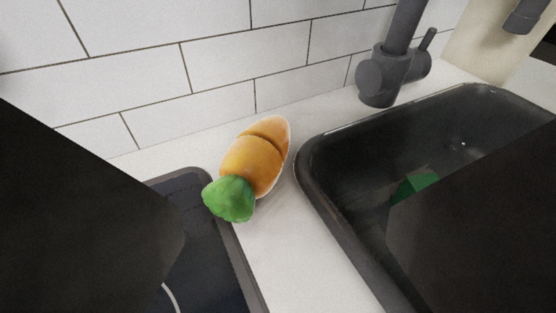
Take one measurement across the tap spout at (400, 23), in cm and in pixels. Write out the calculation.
Real size ≈ 2.0 cm
Edge pixels: (391, 19), (416, 30)
Size in pixels = √((416 - 391)² + (30 - 19)²) = 27 px
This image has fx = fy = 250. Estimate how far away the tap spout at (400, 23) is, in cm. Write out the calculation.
Distance = focal length × real size / size in pixels = 250 × 2.0 / 27 = 18.5 cm
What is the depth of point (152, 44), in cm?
15.1
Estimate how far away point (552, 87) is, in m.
0.27
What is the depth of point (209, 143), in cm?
20.1
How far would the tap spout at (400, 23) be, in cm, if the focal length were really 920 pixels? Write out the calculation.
Distance = focal length × real size / size in pixels = 920 × 2.0 / 27 = 68.1 cm
